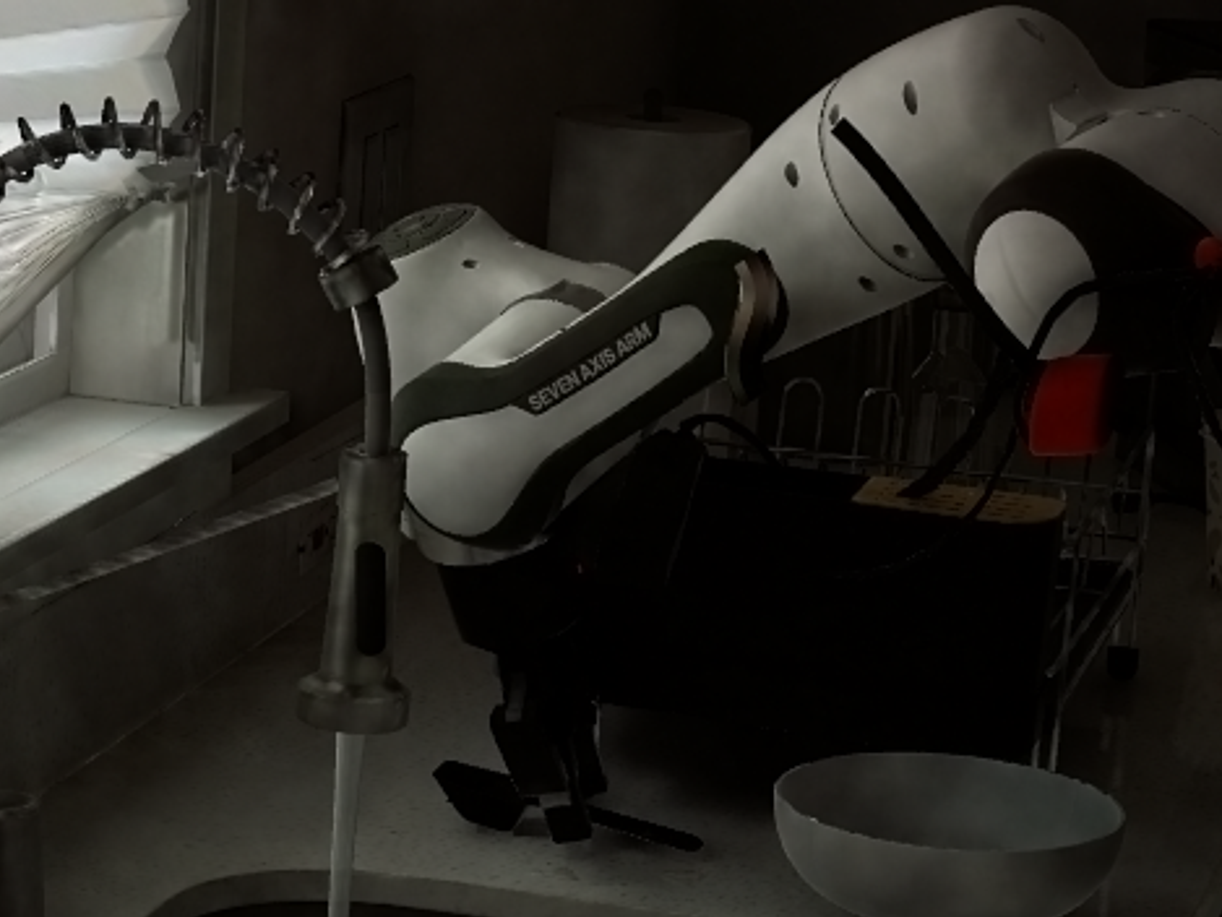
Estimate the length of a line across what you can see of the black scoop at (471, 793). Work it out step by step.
True size ~ 4.9 cm
Edge pixels: (440, 786), (528, 808)
Size in the image = sqrt((528 - 440)**2 + (808 - 786)**2) = 91 px
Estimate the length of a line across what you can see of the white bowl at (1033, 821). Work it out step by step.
True size ~ 17.4 cm
Edge pixels: (782, 846), (1120, 846)
Size in the image = 1120 - 782 = 338 px
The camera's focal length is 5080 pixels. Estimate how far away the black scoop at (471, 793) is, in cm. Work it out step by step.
Distance from the camera = focal length * true size / size in the image = 5080 * 4.9 / 91 = 273.5 cm
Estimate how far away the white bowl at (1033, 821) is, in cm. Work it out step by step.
Distance from the camera = focal length * true size / size in the image = 5080 * 17.4 / 338 = 261.5 cm
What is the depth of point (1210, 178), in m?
2.242
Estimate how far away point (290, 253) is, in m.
3.167
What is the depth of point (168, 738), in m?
2.910
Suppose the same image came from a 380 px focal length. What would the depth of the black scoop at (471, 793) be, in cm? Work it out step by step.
Distance from the camera = focal length * true size / size in the image = 380 * 4.9 / 91 = 20.5 cm
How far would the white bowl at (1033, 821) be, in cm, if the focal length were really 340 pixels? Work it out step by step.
Distance from the camera = focal length * true size / size in the image = 340 * 17.4 / 338 = 17.5 cm
